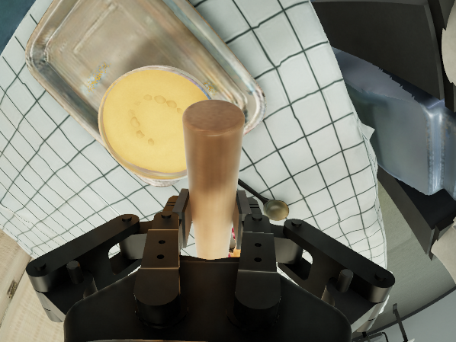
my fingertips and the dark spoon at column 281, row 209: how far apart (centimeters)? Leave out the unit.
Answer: 21.5
